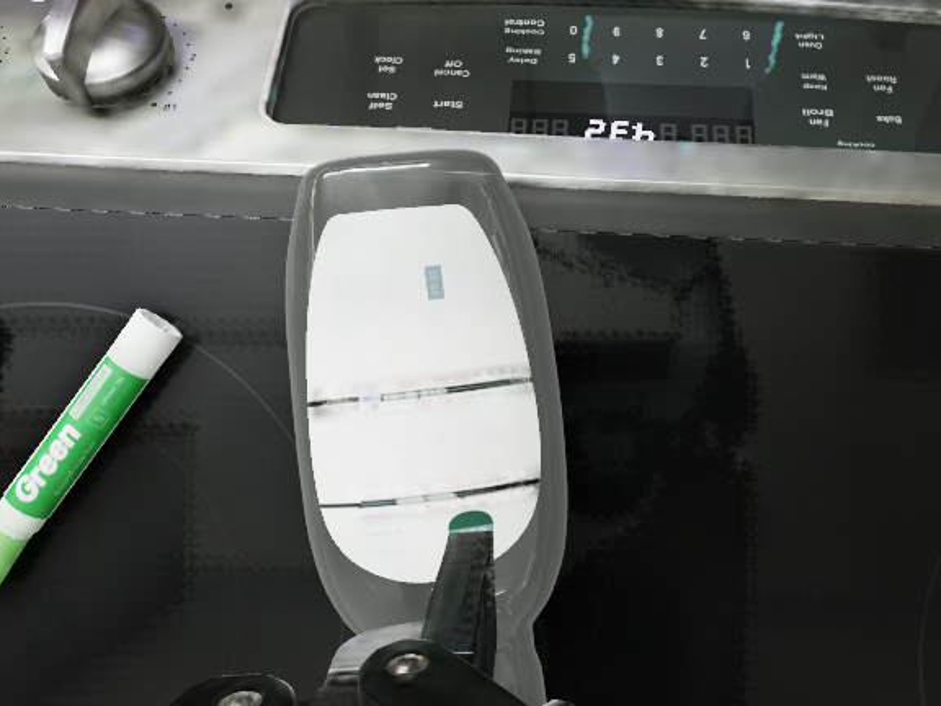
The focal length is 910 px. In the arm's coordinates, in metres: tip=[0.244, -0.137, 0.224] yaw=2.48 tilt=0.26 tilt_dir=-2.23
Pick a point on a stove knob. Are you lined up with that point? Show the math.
Stove knob: at (89, 48)
Where the gripper would land: (643, 453)
Gap right in the image ≈ -0.202 m
Gap up in the image ≈ 0.157 m
Image right, in the arm's axes = (cos(yaw), sin(yaw)) = (cos(2.48), sin(2.48)) = (-0.789, 0.614)
Image up, in the arm's axes = (-sin(yaw), cos(yaw)) = (-0.614, -0.789)
Move = gap right · image right + gap up · image up = -0.202 · (-0.789, 0.614) + 0.157 · (-0.614, -0.789) = (0.063, -0.248) m
Goal = tip + move = (0.244, -0.137) + (0.063, -0.248) = (0.307, -0.385) m
Distance to move = √(0.063² + (-0.248)²) = 0.256 m
Lined up (within 0.02 m)? 0.256 ≥ 0.02, so no
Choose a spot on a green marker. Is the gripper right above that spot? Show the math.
Green marker: at (138, 355)
Where the gripper would land: (643, 453)
Gap right in the image ≈ -0.181 m
Gap up in the image ≈ 0.042 m
Image right, in the arm's axes = (cos(yaw), sin(yaw)) = (cos(2.48), sin(2.48)) = (-0.789, 0.614)
Image up, in the arm's axes = (-sin(yaw), cos(yaw)) = (-0.614, -0.789)
Move = gap right · image right + gap up · image up = -0.181 · (-0.789, 0.614) + 0.042 · (-0.614, -0.789) = (0.117, -0.144) m
Goal = tip + move = (0.244, -0.137) + (0.117, -0.144) = (0.361, -0.281) m
Distance to move = √(0.117² + (-0.144)²) = 0.186 m
Lined up (within 0.02 m)? 0.186 ≥ 0.02, so no
